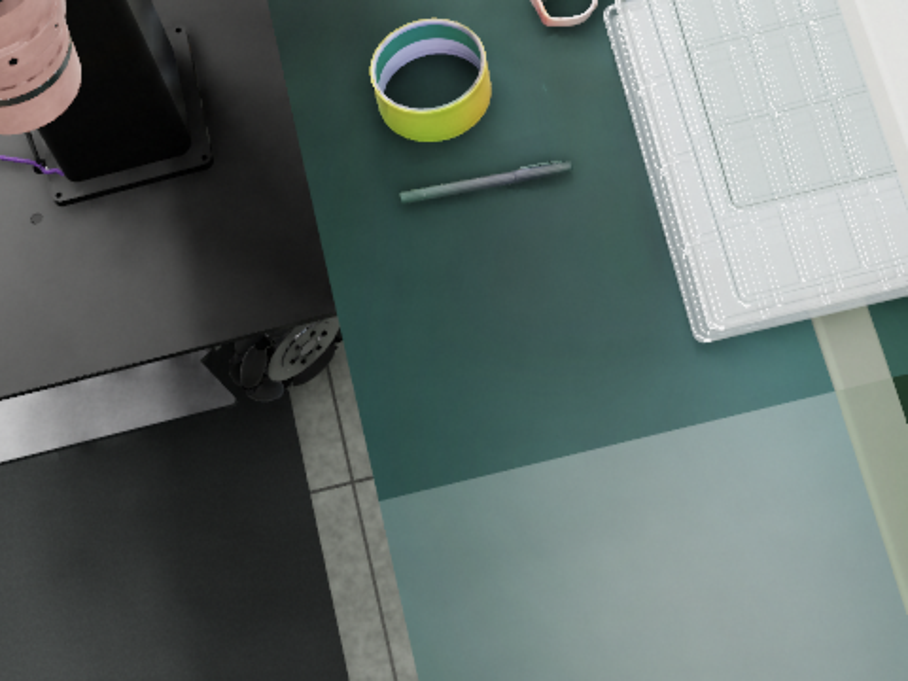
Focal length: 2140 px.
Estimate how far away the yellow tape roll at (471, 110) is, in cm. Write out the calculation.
Real size ≈ 9.8 cm
Edges: (416, 20), (446, 139)
Apparent size = √((446 - 416)² + (139 - 20)²) = 123 px
Depth = focal length · real size / apparent size = 2140 · 9.8 / 123 = 170.5 cm
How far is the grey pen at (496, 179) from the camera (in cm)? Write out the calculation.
Real size ≈ 13.7 cm
Edges: (401, 198), (571, 165)
Apparent size = √((571 - 401)² + (198 - 165)²) = 173 px
Depth = focal length · real size / apparent size = 2140 · 13.7 / 173 = 169.5 cm
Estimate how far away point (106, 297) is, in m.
2.207
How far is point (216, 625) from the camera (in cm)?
239.9
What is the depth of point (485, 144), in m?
1.721
